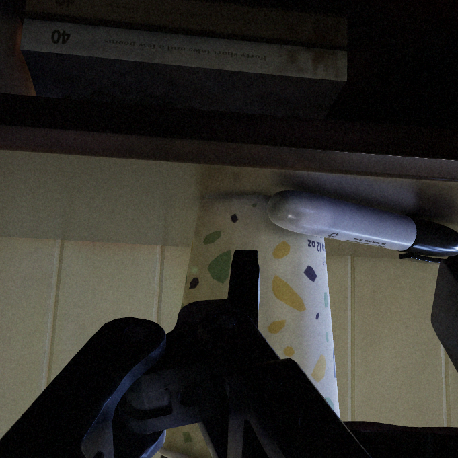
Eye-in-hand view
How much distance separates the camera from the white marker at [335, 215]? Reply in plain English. Relative to the camera, the white marker at [335, 215] sits at a depth of 243 mm.
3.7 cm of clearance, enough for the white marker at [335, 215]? Yes.
